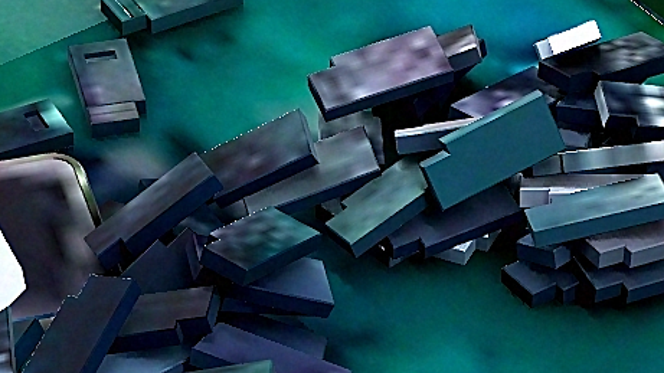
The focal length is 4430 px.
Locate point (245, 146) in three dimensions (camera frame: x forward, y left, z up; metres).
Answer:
(1.326, 0.026, 0.012)

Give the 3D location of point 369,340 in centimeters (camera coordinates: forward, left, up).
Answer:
(129.3, -1.1, -4.5)

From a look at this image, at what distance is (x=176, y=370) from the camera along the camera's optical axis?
1.247 metres

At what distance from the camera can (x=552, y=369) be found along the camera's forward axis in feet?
4.208

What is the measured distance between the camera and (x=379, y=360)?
4.218 ft

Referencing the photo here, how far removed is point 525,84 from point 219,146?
0.099 metres

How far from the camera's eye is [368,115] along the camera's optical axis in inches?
53.59

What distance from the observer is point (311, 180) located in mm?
1320

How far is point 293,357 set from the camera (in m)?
1.246

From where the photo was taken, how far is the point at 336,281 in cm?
131.4

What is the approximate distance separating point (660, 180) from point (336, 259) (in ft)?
0.329

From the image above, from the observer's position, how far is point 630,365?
1284mm

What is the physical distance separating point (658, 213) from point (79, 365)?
18.2cm

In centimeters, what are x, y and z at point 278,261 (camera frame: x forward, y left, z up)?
(125.6, 1.5, -2.1)

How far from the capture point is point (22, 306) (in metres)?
1.290
